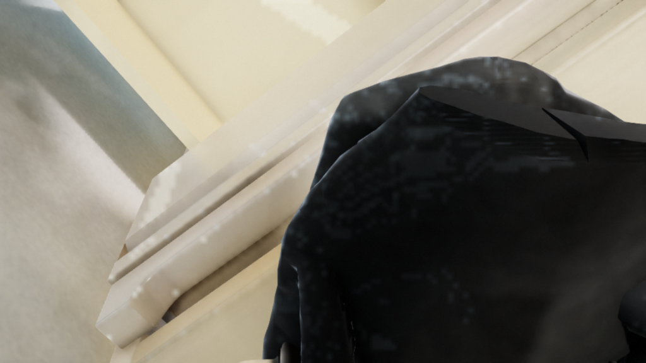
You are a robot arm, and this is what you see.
Input: What's the camera depth reading for the spot at column 163, row 157?
Output: 78.2 centimetres.
Input: Distance of the spot at column 32, row 91 from the lens?
Output: 58.5 centimetres.
Input: which is deeper the spot at column 93, row 30 or the spot at column 580, row 148
Output: The spot at column 93, row 30.
